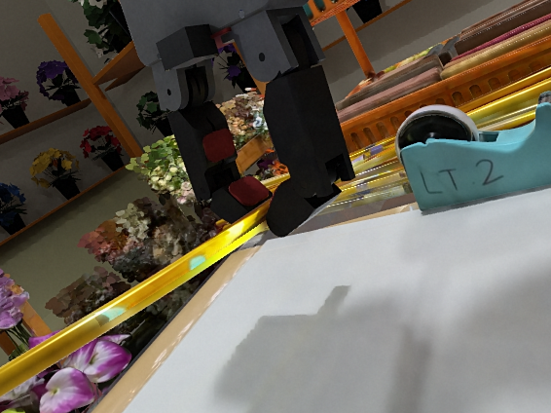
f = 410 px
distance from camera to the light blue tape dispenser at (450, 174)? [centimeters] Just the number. 42.2
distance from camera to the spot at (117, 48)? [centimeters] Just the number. 158.5
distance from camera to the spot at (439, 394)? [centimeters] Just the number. 25.6
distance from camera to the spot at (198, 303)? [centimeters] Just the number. 56.8
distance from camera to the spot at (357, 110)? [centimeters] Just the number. 64.5
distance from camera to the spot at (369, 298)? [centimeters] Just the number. 37.2
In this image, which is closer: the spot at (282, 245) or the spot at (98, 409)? spot at (98, 409)
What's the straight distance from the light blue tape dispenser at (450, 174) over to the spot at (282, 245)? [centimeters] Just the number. 24.6
